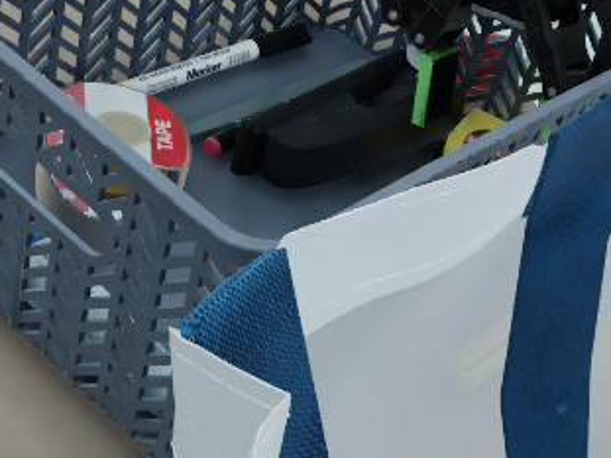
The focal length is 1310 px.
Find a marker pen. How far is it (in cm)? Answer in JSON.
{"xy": [185, 71], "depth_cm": 65.7}
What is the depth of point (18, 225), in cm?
47.9
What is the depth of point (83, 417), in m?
0.486
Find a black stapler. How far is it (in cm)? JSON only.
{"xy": [309, 146], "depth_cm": 61.0}
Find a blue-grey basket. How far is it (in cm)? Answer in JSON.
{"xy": [195, 223], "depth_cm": 40.9}
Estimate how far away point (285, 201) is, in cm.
61.8
